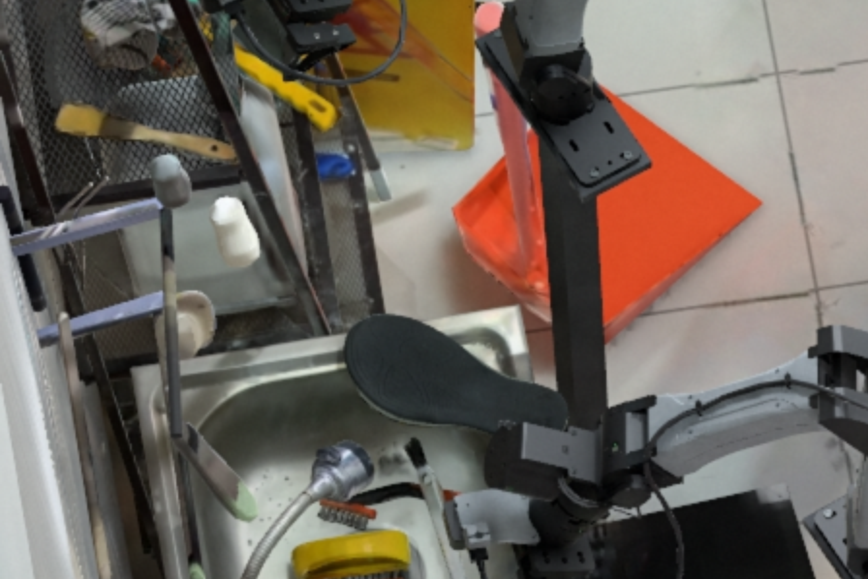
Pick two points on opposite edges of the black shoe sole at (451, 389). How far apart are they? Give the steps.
Physical span ≈ 8.6 cm
Edges: (432, 427), (470, 352)
Apparent span = sqrt((470 - 432)^2 + (427 - 352)^2) = 84 px
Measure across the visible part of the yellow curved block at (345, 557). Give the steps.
Physical span ≈ 11.4 cm
Edges: (292, 565), (408, 548)
Apparent span = sqrt((408 - 292)^2 + (565 - 548)^2) = 117 px
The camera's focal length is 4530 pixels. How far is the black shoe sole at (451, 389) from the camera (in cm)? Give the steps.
Distance = focal length * physical span / apparent span = 4530 * 8.6 / 84 = 463.8 cm
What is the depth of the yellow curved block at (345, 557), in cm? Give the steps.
Distance = focal length * physical span / apparent span = 4530 * 11.4 / 117 = 441.4 cm
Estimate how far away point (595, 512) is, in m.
4.12
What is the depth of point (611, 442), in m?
4.04
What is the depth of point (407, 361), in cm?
439.0
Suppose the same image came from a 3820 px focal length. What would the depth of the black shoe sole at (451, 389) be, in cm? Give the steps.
Distance = focal length * physical span / apparent span = 3820 * 8.6 / 84 = 391.1 cm
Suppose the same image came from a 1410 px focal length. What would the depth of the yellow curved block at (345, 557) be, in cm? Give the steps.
Distance = focal length * physical span / apparent span = 1410 * 11.4 / 117 = 137.4 cm
